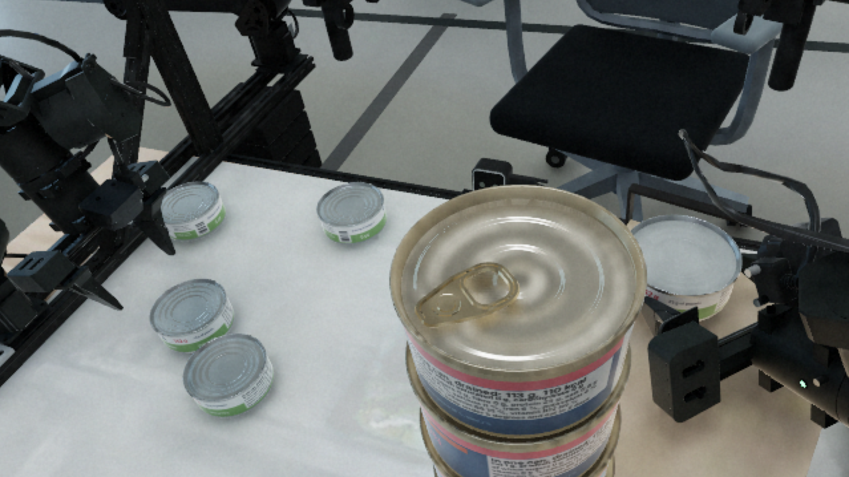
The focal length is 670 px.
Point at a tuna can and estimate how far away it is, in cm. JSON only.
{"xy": [354, 213], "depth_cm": 84.2}
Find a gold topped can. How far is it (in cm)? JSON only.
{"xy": [476, 275], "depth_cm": 23.5}
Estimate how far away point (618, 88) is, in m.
1.602
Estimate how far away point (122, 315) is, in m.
0.804
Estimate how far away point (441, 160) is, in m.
2.287
